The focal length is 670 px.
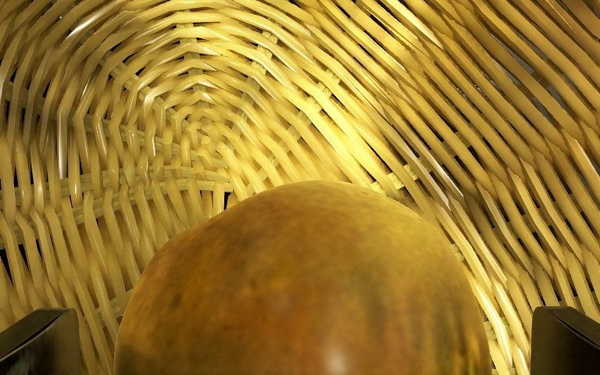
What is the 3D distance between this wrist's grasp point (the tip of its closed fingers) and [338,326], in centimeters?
3.8

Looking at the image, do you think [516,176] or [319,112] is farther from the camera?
[319,112]

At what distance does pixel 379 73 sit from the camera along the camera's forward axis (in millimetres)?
163

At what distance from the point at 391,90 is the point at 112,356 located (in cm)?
9.1

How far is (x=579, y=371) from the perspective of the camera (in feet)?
0.31

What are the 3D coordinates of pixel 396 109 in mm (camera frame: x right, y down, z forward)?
(24, -19, 165)

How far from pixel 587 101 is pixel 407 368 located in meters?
0.07

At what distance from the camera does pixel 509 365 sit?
15.4 centimetres

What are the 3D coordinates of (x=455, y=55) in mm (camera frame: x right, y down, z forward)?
(35, -29, 149)

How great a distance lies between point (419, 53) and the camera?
6.12 inches

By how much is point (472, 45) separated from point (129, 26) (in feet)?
0.28

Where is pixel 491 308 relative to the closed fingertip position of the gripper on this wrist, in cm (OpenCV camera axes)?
(4.3, -0.2, 2.8)

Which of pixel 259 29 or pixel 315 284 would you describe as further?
pixel 259 29

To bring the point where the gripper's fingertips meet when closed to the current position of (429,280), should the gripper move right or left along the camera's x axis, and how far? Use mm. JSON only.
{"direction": "right", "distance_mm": 18}

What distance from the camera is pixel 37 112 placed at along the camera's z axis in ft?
0.53

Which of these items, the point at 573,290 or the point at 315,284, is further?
the point at 573,290

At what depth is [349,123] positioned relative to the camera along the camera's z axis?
0.547 ft

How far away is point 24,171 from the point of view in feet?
0.51

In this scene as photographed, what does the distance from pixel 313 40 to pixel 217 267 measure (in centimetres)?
8.8

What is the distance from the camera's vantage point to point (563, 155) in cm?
14.0

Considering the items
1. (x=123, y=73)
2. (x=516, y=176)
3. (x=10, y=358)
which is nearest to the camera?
(x=10, y=358)

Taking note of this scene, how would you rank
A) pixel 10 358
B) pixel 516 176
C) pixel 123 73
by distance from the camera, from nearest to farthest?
pixel 10 358 < pixel 516 176 < pixel 123 73

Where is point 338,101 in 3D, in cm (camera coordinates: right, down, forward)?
(1.0, -2.2, 17.4)

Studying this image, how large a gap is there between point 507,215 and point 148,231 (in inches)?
3.30

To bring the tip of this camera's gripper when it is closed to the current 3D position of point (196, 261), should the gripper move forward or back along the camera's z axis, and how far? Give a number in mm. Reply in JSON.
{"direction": "back", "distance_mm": 23}

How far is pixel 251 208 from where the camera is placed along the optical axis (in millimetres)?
108

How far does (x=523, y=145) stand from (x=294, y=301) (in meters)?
0.08
